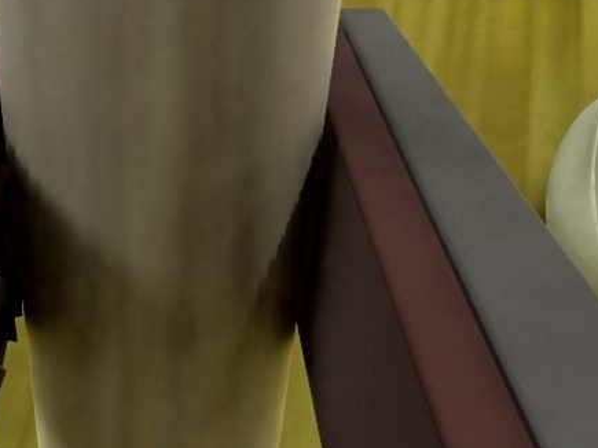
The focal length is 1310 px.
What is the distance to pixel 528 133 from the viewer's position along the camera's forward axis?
0.510m

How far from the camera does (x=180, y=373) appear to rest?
0.267 ft

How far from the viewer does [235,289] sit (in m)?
0.077

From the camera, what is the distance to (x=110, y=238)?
7.2cm

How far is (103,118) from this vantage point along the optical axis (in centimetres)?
6.5

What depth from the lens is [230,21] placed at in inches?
2.39

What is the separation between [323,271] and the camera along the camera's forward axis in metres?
0.077

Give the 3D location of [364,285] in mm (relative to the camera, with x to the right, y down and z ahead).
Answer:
(3, 3, 63)

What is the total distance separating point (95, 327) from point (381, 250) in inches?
1.00

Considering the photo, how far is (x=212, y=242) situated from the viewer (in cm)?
7.3

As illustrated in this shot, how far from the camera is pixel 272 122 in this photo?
68 mm

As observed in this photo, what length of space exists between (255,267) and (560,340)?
2.8cm

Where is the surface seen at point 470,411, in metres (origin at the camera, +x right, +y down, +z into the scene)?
(0.006, 0.007, 0.048)

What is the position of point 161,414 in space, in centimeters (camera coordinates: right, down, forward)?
(-0.9, 1.2, 8.5)
